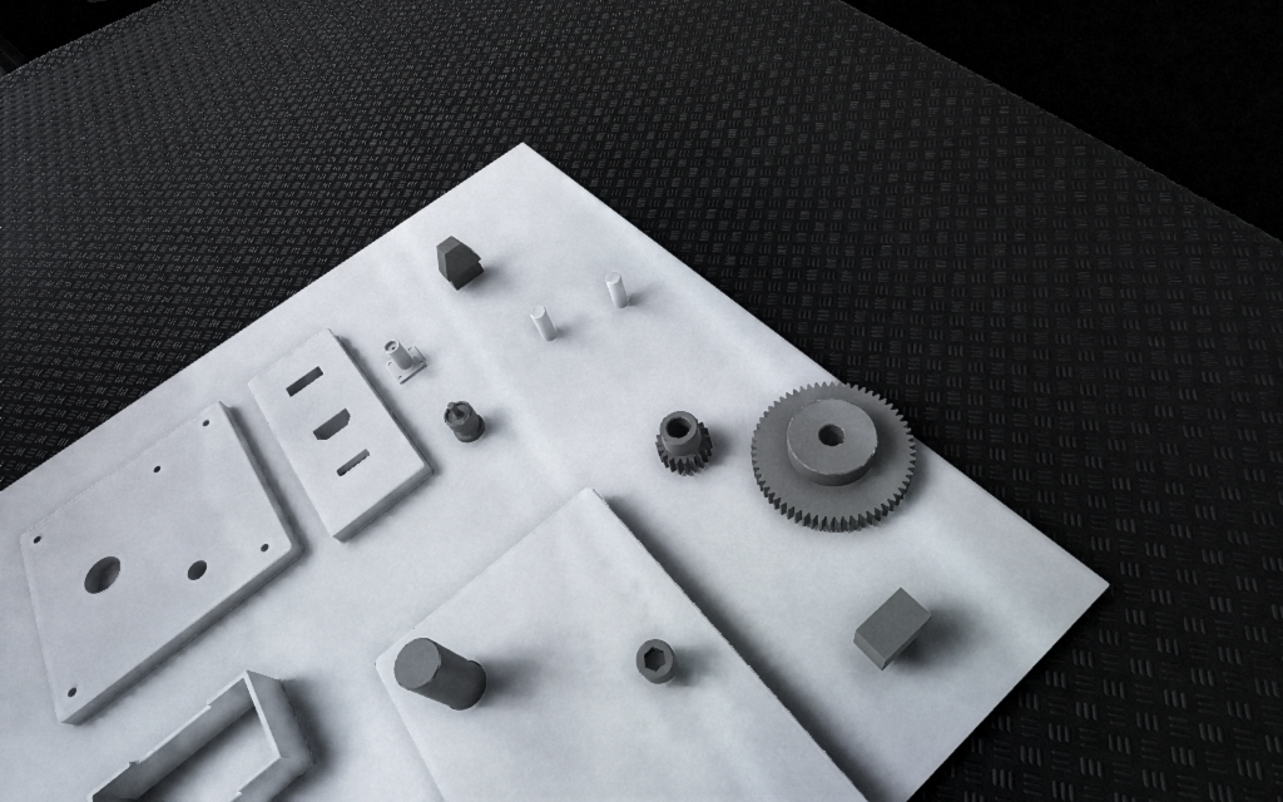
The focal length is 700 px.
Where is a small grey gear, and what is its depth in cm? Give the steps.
Pixel: (678, 447)
Opposite edges: (674, 412), (690, 468)
Size in the image = √((690 − 674)² + (468 − 412)²) = 58 px
Physical size ≈ 2.5 cm
Distance from the camera = focal length × physical size / size in the image = 700 × 2.5 / 58 = 30.2 cm
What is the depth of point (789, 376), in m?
0.309
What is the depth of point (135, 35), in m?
0.662
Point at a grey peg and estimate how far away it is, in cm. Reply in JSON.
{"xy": [442, 666], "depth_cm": 22.2}
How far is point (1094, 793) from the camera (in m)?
0.215
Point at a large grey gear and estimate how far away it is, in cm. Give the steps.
Pixel: (836, 464)
Opposite edges: (751, 443), (913, 470)
Size in the image = √((913 − 751)² + (470 − 443)²) = 164 px
Physical size ≈ 6.2 cm
Distance from the camera = focal length × physical size / size in the image = 700 × 6.2 / 164 = 26.5 cm
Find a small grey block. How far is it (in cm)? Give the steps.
Pixel: (878, 642)
Opposite edges: (864, 654), (918, 602)
Size in the image = √((918 − 864)² + (654 − 602)²) = 75 px
Physical size ≈ 2.5 cm
Distance from the camera = focal length × physical size / size in the image = 700 × 2.5 / 75 = 23.3 cm
